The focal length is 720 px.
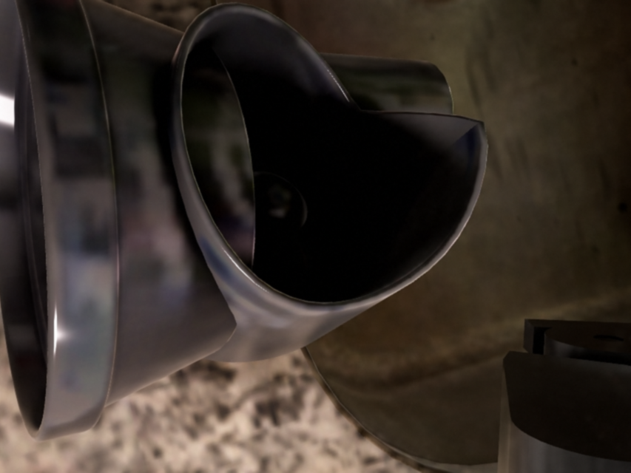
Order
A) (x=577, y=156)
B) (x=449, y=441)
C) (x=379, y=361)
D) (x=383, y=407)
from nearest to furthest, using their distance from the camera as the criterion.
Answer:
(x=449, y=441) < (x=383, y=407) < (x=379, y=361) < (x=577, y=156)

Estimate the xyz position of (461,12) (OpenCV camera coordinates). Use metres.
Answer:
(0.081, -0.125, 0.403)

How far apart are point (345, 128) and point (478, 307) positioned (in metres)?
0.227

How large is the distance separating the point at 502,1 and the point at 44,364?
33.0 cm

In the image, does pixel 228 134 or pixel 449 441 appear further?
pixel 449 441

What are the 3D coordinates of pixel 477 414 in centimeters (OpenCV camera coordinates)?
(7.0, 7.6, 31.2)

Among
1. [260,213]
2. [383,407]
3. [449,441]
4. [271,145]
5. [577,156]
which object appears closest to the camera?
[260,213]

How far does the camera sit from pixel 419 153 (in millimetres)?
176

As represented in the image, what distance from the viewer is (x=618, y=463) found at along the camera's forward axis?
0.045 m

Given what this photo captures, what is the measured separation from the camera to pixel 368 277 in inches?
7.59

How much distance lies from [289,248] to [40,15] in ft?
0.357

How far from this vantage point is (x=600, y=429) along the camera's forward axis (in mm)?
51

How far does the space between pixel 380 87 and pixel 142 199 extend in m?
0.098

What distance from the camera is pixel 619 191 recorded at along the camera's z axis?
0.413m

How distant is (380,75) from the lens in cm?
20.3

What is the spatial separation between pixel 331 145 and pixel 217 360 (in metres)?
0.065

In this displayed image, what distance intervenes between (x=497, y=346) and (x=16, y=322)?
264mm

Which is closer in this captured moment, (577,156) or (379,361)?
(379,361)

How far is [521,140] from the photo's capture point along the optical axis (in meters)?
0.404

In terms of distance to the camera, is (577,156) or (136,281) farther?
(577,156)

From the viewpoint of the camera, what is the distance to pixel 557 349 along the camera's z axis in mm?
74

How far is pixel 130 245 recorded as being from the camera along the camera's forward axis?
0.122 metres

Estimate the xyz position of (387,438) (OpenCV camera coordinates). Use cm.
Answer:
(2.5, 6.9, 24.8)
